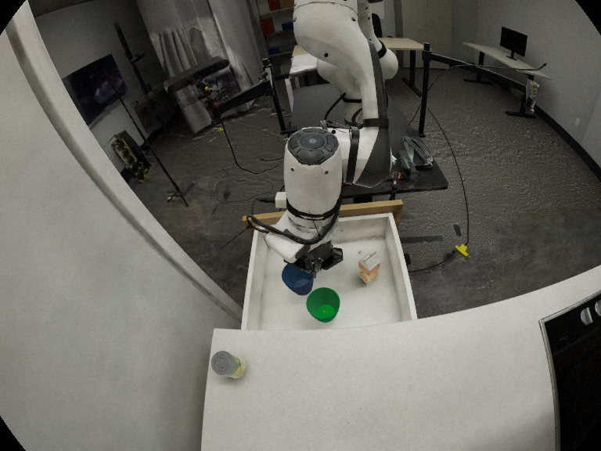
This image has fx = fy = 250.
distance between the green cup at 324,302 and the tied grey cable at 411,155 ... 26 inches
range to the spot at 343,370 ... 14 inches
the green cup at 324,302 observed depth ... 24 inches
sensor-to-spot at 58,249 distance ... 8 inches
viewer distance to the tied grey cable at 411,155 ... 35 inches
depth of the spot at 102,301 ... 10 inches
sensor-to-spot at 253,174 distance ... 87 inches
